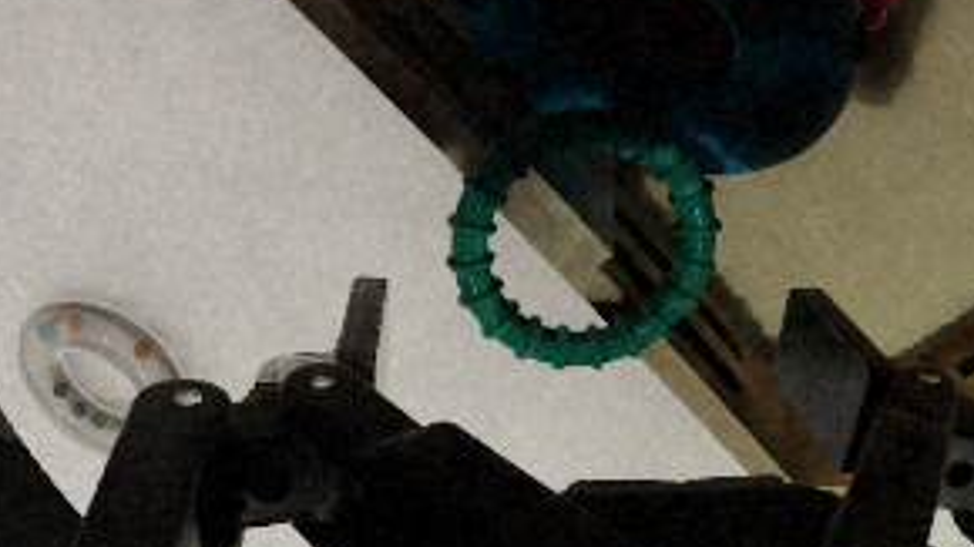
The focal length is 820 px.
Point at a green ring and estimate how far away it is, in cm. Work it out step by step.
Pixel: (478, 209)
Endpoints: (474, 312), (694, 158)
Size in the image = √((694 - 474)² + (312 - 158)²) = 269 px
Actual size ≈ 6.0 cm
Depth = focal length × actual size / size in the image = 820 × 6.0 / 269 = 18.3 cm
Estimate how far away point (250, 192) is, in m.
0.271
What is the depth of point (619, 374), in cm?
27.3
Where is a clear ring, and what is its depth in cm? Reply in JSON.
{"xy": [75, 424], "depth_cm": 33.1}
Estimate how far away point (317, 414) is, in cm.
10.8
